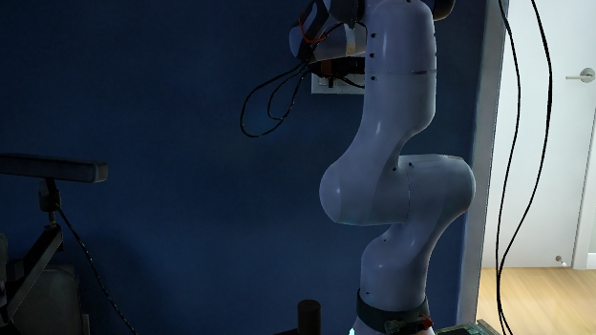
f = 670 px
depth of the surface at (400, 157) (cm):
107.2
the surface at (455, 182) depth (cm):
105.5
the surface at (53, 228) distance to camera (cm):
104.0
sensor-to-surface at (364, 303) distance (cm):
112.8
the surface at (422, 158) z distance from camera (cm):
107.1
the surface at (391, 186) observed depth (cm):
103.1
